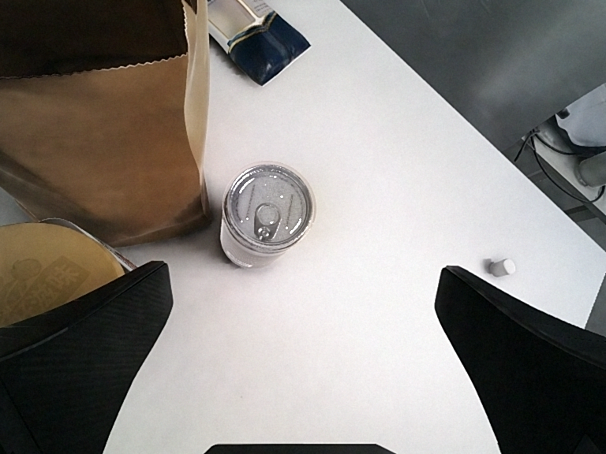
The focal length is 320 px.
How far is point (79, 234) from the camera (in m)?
0.176
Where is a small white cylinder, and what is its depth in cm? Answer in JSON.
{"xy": [506, 268], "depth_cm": 41.3}
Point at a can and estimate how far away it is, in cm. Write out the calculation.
Position in the image: (260, 228)
Opposite edges: (222, 214), (315, 214)
Size in pixels = 315 - 222 = 93 px
True size: about 7.1 cm
Depth = focal length * true size / size in pixels = 320 * 7.1 / 93 = 24.4 cm
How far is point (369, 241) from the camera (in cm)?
39.7
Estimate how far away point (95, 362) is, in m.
0.084
